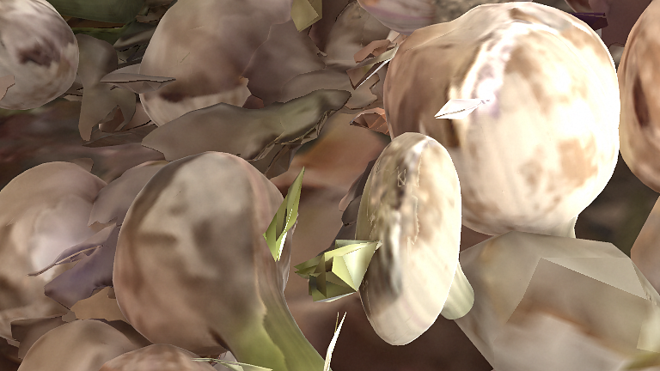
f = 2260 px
- Guess how far the garlic bulb at pixel (395, 292) is from the lens. Use mm. Reply in plain English.
- 444 mm from the camera.
- Could you estimate how far the point at (300, 141) is from the camera? Use mm. Reply in plain English.
- 537 mm.
- What is the Euclidean distance between the garlic bulb at pixel (395, 292) and the point at (300, 141)? Use mm. Reply in plain English.
- It comes to 101 mm.
- Give me the depth of the point at (194, 119). Use mm. Reply in plain English.
- I'd say 551 mm.
- So how far is the point at (653, 282) from the point at (120, 306)? Use mm. Reply in plain English.
- 118 mm or so.
